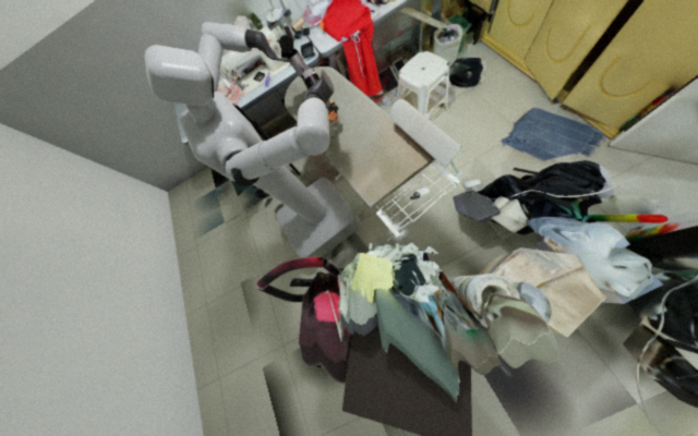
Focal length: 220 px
nearer the camera? the yellow paper sheet at column 371, row 271 or the white plastic stool at column 420, row 72
Answer:
the yellow paper sheet
Is the surface at column 518, row 227 or the blue denim mat at column 541, row 137 the nearer one?
Answer:
the surface at column 518, row 227
Would you say the black backpack at column 582, row 176 is behind the surface at column 364, row 80, depth-wise, from the camera's view? Reply YES or NO.
Answer:
NO
distance from the black backpack at column 582, row 176 to the white plastic stool at column 420, row 72? No need to be exact. Spell it out.
Answer:
one hundred twenty-one centimetres
The yellow paper sheet at column 371, row 271 is how far from the surface at column 205, row 213? No need to be exact. Spell it out.
Answer:
two hundred seventeen centimetres
